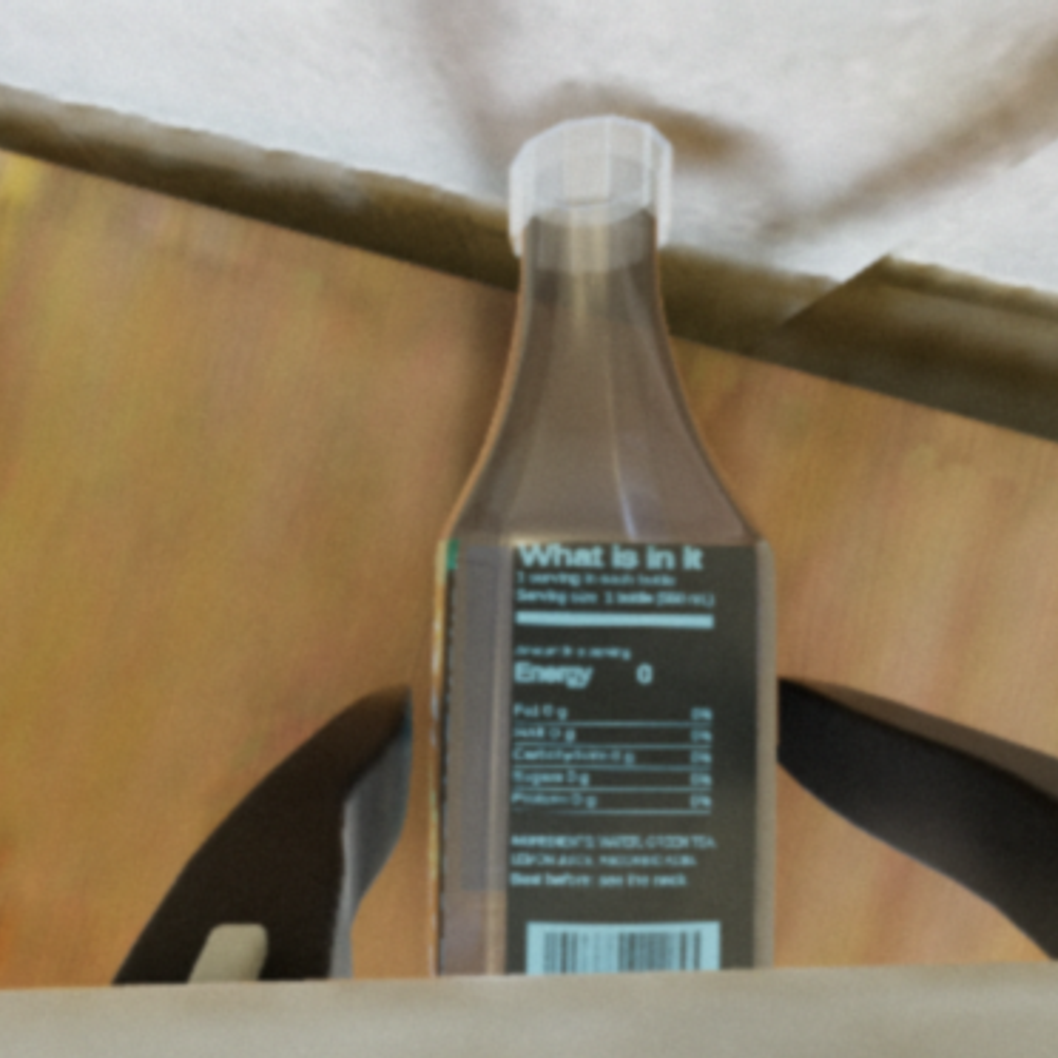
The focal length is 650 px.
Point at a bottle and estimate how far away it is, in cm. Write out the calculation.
Position in the image: (598, 695)
Edges: (437, 546), (772, 546)
Apparent size = 772 - 437 = 335 px
Real size ~ 6.2 cm
Distance from the camera = focal length * real size / apparent size = 650 * 6.2 / 335 = 12.0 cm
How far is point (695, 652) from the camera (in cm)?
11.6
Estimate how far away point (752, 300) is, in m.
0.22
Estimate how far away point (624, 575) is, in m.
0.12
